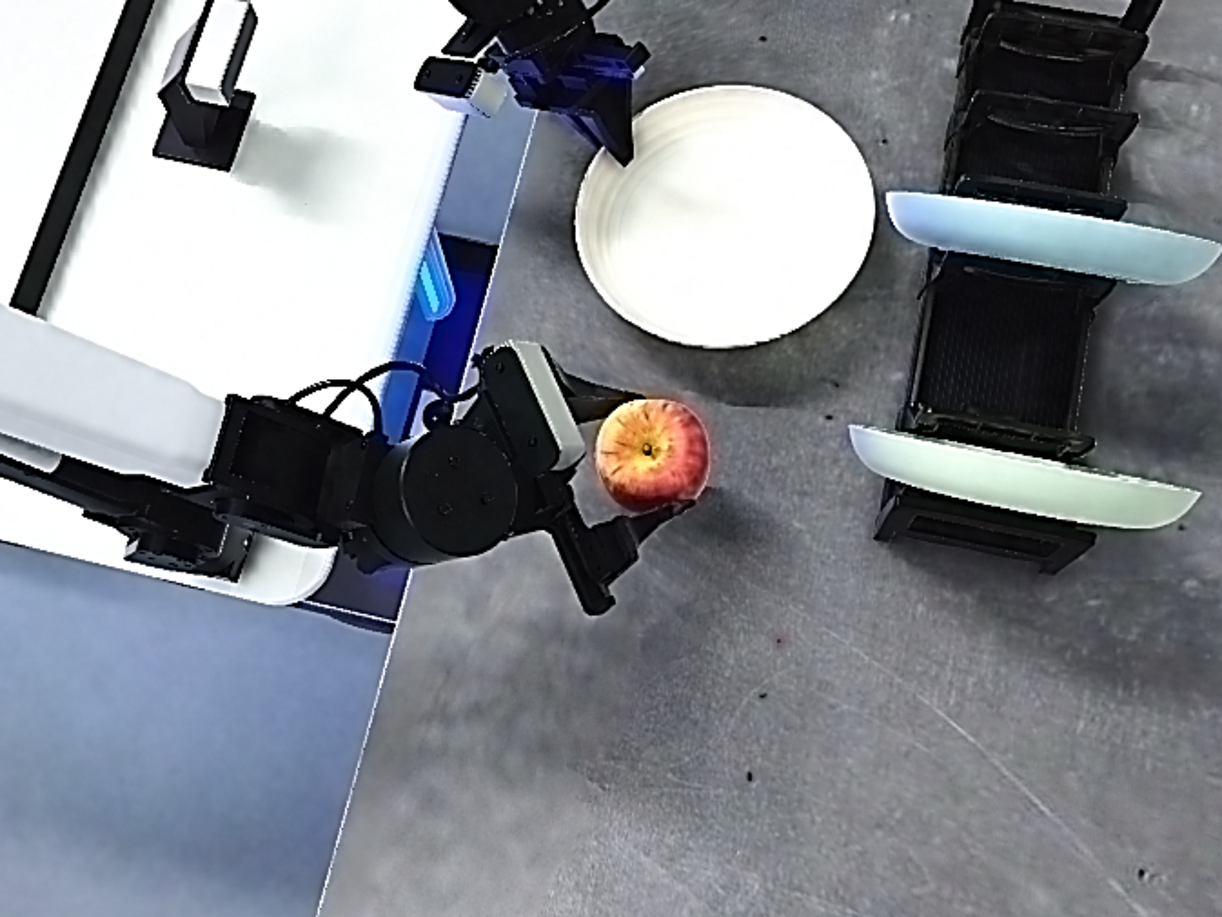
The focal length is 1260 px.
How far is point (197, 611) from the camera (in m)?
1.620
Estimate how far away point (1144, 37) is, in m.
0.820
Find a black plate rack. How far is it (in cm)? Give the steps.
Position in the image: (1072, 80)
Edge pixels: (957, 72), (1121, 97)
Span in the image = sqrt((1121 - 957)**2 + (97 - 72)**2) = 166 px
True span ~ 11.3 cm
Distance = focal length * true span / span in the image = 1260 * 11.3 / 166 = 85.8 cm
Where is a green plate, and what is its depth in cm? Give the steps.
Position in the image: (892, 458)
Edge pixels: (855, 449), (1181, 515)
Span in the image = sqrt((1181 - 855)**2 + (515 - 449)**2) = 333 px
True span ~ 17.3 cm
Distance = focal length * true span / span in the image = 1260 * 17.3 / 333 = 65.5 cm
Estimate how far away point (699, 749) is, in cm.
79.7
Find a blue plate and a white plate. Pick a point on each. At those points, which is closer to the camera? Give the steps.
Blue plate: pixel (1054, 249), depth ~ 68.7 cm
White plate: pixel (712, 173), depth ~ 87.1 cm
Comparison: 68.7 < 87.1
Answer: blue plate
